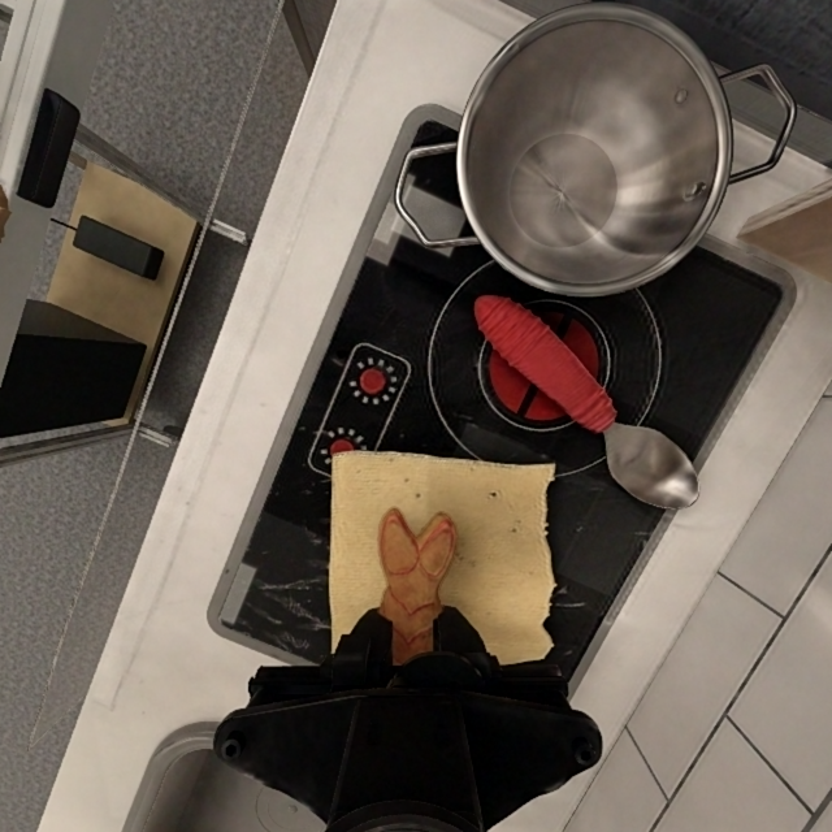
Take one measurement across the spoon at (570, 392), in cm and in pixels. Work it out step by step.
Physical span ≈ 13.6 cm
Endpoints: (474, 303), (691, 505)
Apparent span = √((691 − 474)² + (505 − 303)²) = 296 px
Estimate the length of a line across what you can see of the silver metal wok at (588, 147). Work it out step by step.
Physical span ≈ 10.1 cm
Endpoints: (495, 55), (692, 249)
Apparent span = √((692 − 495)² + (249 − 55)²) = 276 px
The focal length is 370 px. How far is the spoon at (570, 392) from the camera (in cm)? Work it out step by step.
Depth = focal length × physical span / apparent span = 370 × 13.6 / 296 = 17.0 cm
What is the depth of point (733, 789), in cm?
14.8
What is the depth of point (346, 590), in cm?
18.5
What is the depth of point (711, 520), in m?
0.19
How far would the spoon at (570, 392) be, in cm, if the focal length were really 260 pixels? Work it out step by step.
Depth = focal length × physical span / apparent span = 260 × 13.6 / 296 = 11.9 cm
